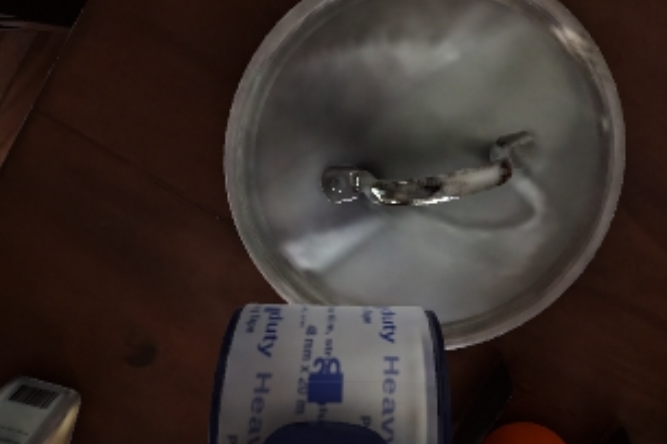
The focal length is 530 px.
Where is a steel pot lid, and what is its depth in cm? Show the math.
Pixel: (460, 208)
Opposite edges: (238, 89), (618, 199)
Size in the image = √((618 − 238)² + (199 − 89)²) = 396 px
True size ≈ 19.1 cm
Depth = focal length × true size / size in the image = 530 × 19.1 / 396 = 25.6 cm
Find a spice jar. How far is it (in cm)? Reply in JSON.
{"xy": [20, 416], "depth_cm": 27.8}
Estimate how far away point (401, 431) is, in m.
0.118
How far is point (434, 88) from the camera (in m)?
0.244
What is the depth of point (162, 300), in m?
0.303
